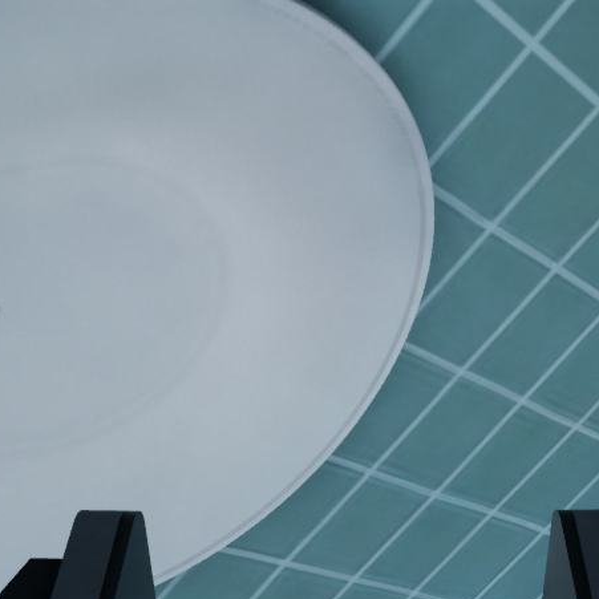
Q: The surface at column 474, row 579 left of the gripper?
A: nope
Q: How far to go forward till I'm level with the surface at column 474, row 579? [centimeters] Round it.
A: 25
